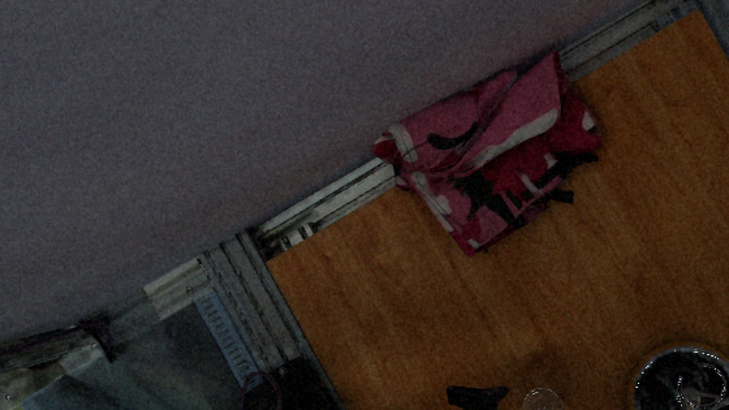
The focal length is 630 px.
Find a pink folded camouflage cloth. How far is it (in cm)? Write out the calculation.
Pixel: (492, 164)
Endpoints: (422, 197), (588, 106)
Apparent span = √((588 − 422)² + (197 − 106)²) = 189 px
Real span ≈ 25.4 cm
Depth = focal length × real span ÷ apparent span = 630 × 25.4 ÷ 189 = 84.7 cm
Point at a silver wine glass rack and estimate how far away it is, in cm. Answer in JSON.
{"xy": [682, 408], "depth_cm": 85.3}
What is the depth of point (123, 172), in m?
0.472
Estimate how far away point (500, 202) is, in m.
0.850
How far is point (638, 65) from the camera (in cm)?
85.5
